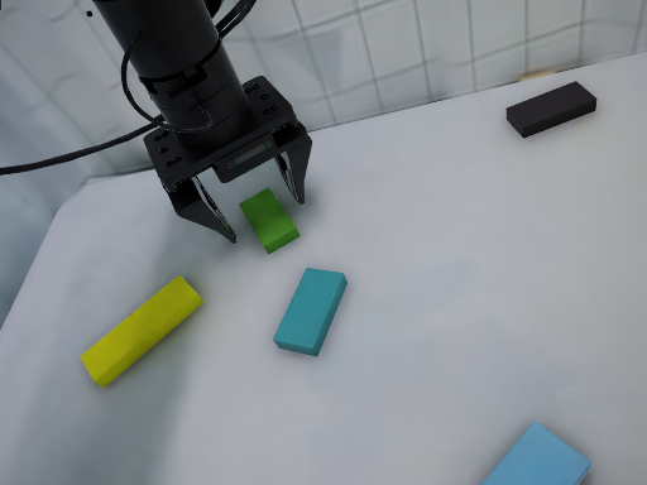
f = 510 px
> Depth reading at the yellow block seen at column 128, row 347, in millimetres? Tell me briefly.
It's roughly 383 mm from the lens.
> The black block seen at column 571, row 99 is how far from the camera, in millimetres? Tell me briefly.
Looks like 418 mm.
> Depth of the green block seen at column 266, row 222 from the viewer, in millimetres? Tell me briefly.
Around 428 mm.
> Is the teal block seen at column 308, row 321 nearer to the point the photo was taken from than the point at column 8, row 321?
Yes.
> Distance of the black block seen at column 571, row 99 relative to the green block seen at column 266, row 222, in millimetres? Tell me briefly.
The distance is about 270 mm.
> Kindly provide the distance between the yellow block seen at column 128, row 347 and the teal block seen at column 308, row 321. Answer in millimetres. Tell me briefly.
142 mm
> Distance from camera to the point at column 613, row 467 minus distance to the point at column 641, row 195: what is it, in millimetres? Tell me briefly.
Something like -98 mm.
